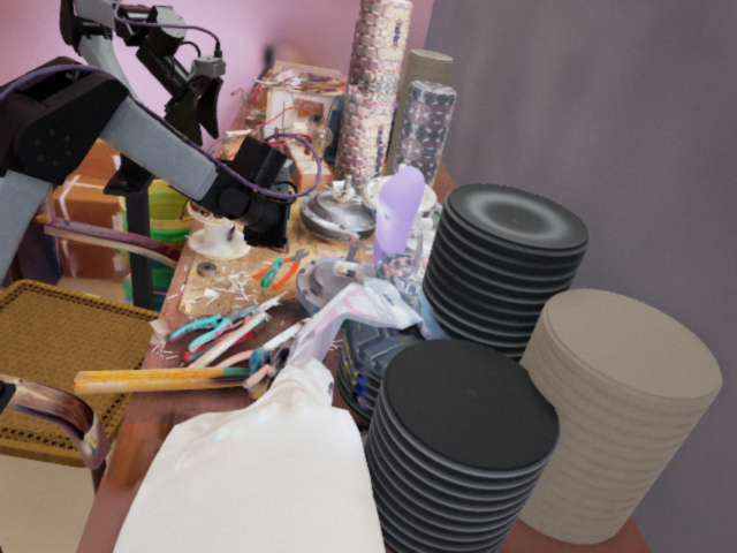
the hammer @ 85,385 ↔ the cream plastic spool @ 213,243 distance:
41.9 centimeters
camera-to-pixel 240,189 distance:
76.0 centimeters
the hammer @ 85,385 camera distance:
70.8 centimeters
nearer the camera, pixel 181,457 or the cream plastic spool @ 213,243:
pixel 181,457
